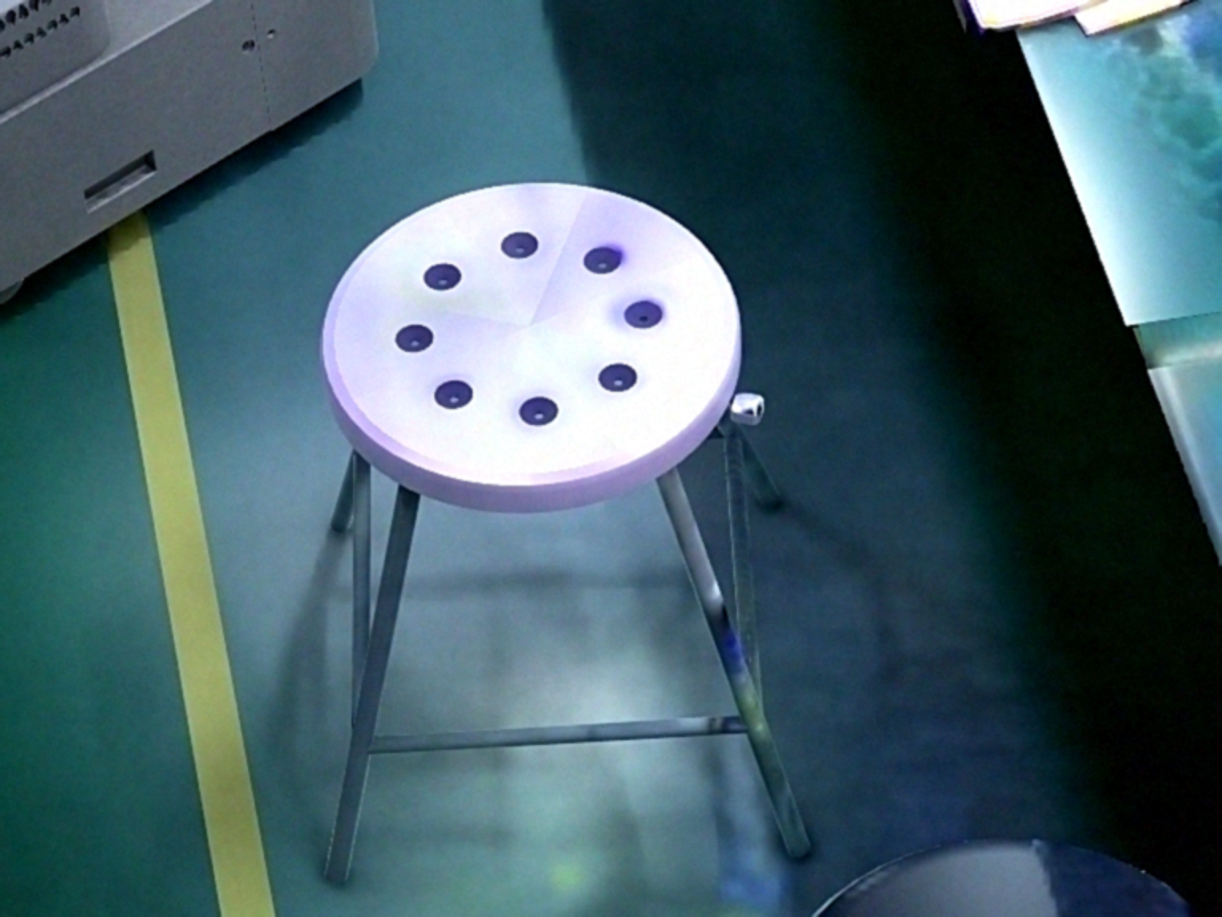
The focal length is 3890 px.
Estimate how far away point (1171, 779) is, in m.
3.112
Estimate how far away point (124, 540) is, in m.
3.329
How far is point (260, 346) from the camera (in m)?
3.473
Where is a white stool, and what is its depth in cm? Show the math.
Location: (532, 338)
Opposite edges: (527, 183), (560, 743)
Apparent size = sqrt((560 - 527)**2 + (743 - 183)**2) = 561 px
Real size ~ 43.2 cm
Depth = focal length * real size / apparent size = 3890 * 43.2 / 561 = 299.6 cm
